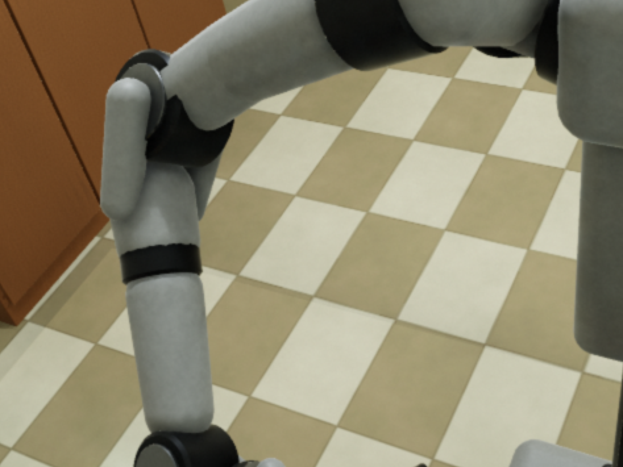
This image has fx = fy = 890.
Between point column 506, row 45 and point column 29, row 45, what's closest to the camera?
Looks like point column 506, row 45.
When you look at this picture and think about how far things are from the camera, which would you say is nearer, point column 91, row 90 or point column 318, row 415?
The closer one is point column 318, row 415.
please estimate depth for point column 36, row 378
2.08 m or so.
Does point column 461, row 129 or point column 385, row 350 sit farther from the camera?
Point column 461, row 129 is more distant.
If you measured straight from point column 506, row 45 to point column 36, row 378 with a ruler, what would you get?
Roughly 1.70 m in a straight line.
